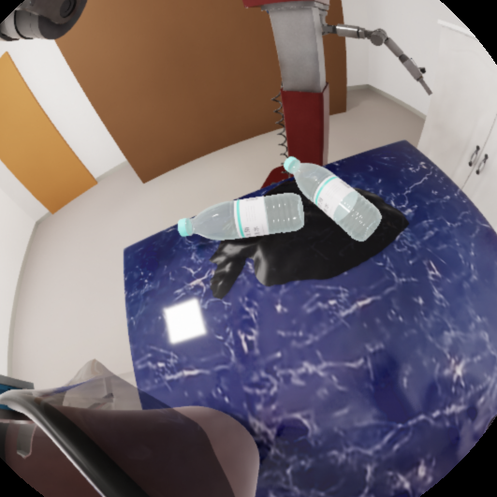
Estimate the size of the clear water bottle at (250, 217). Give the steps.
True size ≈ 19.5 cm
Edges: (185, 227), (303, 210)
Apparent size = sqrt((303 - 185)^2 + (227 - 210)^2) = 119 px
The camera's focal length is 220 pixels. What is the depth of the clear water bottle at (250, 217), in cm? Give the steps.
Distance from the camera = focal length * true size / apparent size = 220 * 19.5 / 119 = 36.1 cm
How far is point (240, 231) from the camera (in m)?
0.34
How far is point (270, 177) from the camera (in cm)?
111.7
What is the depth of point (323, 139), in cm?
64.0
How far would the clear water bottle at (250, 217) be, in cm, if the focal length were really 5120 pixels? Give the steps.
Distance from the camera = focal length * true size / apparent size = 5120 * 19.5 / 119 = 839.0 cm
